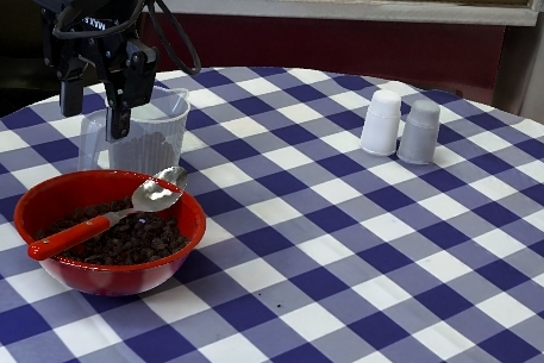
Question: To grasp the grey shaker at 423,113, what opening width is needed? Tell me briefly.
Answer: Around 0.038 m, I'd say.

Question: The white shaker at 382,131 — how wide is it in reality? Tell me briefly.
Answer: 0.039 m wide.

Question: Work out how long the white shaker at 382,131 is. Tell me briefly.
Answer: I'd say 0.076 m.

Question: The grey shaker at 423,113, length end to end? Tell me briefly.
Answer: About 0.077 m.

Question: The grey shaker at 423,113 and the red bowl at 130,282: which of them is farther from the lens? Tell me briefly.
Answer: The grey shaker, I'd say.

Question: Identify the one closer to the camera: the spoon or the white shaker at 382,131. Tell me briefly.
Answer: The spoon.

